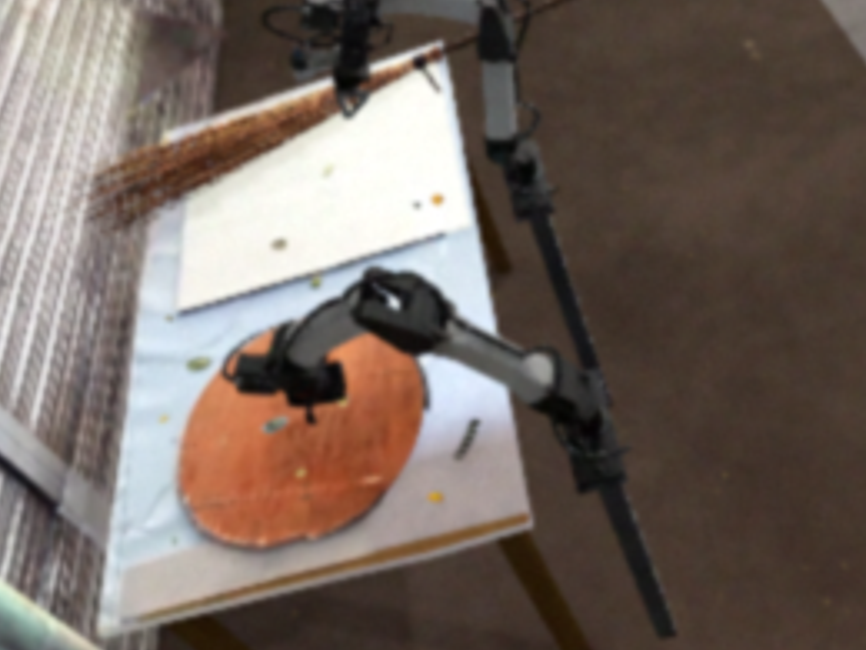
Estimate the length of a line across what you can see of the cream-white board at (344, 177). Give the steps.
Real span ≈ 65.3 cm
Endpoints: (183, 226), (452, 145)
Apparent span = sqrt((452 - 183)^2 + (226 - 145)^2) = 281 px
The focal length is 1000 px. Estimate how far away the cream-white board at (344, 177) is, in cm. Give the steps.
Distance = focal length * real span / apparent span = 1000 * 65.3 / 281 = 232.4 cm
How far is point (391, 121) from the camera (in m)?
2.330
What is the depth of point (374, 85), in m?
2.395
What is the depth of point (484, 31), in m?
1.735
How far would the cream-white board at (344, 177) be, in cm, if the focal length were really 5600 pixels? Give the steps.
Distance = focal length * real span / apparent span = 5600 * 65.3 / 281 = 1301.4 cm
